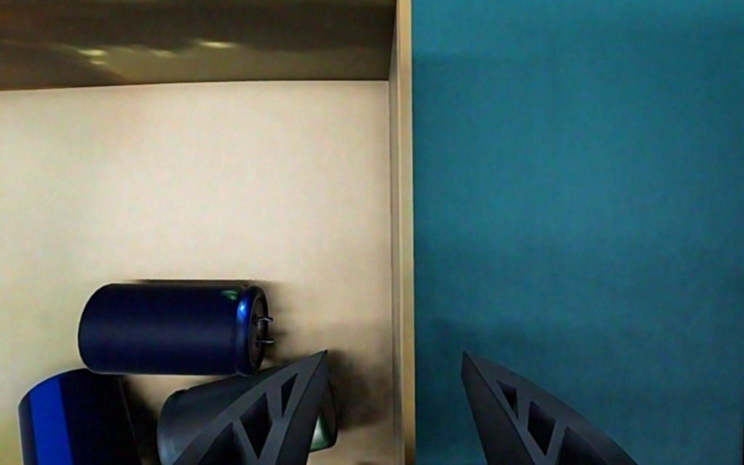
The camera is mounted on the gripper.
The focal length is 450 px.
- What's the grasp width for the navy blue capacitor seen at (215, 314)? (Unit: cm) Just the number.
= 3.4
